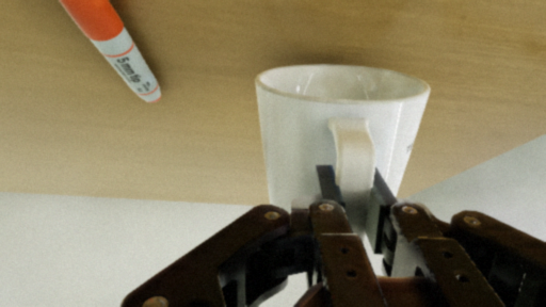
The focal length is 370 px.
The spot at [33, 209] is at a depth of 25.7 inches.
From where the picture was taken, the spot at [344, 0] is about 7.8 inches away.
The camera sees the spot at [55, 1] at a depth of 8.1 inches.
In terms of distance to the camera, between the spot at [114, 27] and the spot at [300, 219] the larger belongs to the spot at [114, 27].
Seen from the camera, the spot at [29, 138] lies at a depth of 15.7 inches.
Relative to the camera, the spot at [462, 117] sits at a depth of 13.0 inches.
